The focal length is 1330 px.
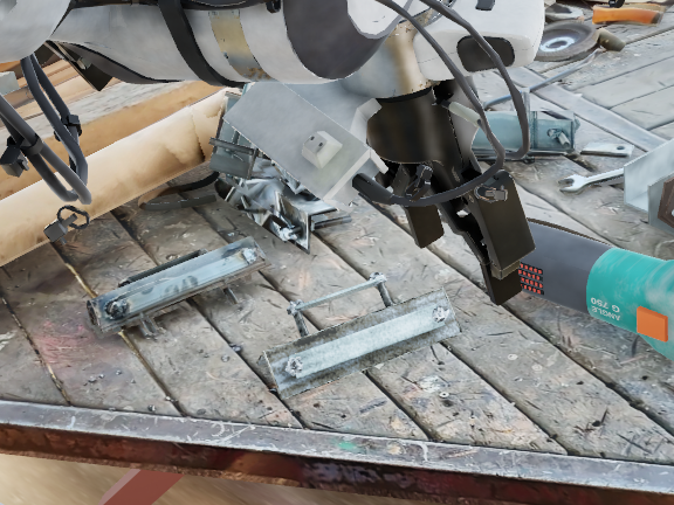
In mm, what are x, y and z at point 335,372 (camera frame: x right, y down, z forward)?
(-2, 105, 1164)

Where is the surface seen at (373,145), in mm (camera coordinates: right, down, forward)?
(23, -66, 821)

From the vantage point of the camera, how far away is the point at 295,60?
25.95 inches

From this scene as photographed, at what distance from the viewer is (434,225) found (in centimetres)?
93.1

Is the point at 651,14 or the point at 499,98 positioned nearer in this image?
the point at 499,98

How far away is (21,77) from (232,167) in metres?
0.45

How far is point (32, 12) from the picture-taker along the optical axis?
1.591ft

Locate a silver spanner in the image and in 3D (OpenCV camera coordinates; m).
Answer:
[597, 179], at (0.276, -0.077, 1.398)

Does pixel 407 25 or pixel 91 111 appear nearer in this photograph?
pixel 407 25

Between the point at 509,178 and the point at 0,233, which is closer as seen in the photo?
the point at 509,178

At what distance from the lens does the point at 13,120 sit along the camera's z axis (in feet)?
1.45

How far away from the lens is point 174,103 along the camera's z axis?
1611 millimetres

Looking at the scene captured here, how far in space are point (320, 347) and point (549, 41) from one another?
0.75 m

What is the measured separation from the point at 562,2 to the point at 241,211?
0.66 meters

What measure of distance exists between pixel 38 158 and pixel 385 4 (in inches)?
8.42

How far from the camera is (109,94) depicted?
161.0cm

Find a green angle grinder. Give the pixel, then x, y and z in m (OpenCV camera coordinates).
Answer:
(662, 301), at (0.270, 0.040, 1.093)

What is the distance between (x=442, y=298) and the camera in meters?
1.20

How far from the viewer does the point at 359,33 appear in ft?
2.17
